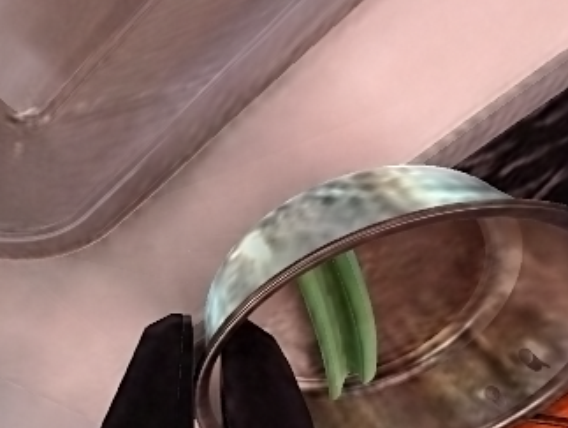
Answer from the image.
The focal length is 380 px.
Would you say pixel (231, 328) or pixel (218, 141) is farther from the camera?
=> Pixel (218, 141).
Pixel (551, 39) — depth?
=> About 5.1 inches.
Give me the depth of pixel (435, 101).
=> About 5.0 inches.
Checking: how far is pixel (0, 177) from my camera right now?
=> About 4.6 inches.
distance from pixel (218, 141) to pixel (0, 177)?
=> About 3.1 inches.
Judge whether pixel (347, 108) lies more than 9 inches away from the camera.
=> No.
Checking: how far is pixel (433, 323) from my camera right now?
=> About 5.1 inches.
